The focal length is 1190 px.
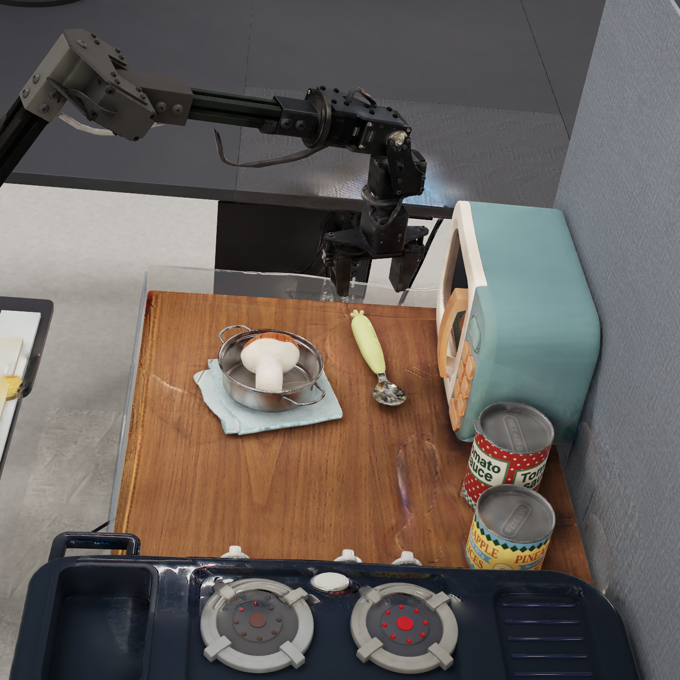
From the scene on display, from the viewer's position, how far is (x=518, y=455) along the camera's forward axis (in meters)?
1.005

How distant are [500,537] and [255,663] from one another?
232 millimetres

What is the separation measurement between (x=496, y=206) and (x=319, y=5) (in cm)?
73.2

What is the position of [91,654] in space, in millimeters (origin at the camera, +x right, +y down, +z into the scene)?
(-184, 233, 882)

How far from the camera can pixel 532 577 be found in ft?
3.105

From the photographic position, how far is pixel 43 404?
82.79 inches

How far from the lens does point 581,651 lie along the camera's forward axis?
899mm

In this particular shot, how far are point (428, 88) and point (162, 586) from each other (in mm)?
912

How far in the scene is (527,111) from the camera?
158.2 centimetres

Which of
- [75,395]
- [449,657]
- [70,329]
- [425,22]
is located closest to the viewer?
[449,657]

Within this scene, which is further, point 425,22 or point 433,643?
point 425,22

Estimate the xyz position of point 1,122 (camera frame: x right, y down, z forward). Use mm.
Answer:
(-261, -168, 919)

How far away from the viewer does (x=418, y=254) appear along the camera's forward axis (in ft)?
3.745

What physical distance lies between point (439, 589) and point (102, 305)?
5.041ft

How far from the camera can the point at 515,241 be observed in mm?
1133

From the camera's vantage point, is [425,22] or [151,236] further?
[151,236]

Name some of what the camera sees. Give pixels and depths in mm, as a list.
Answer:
- spoon [373,357]: 1190 mm

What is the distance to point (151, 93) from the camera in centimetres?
93.2
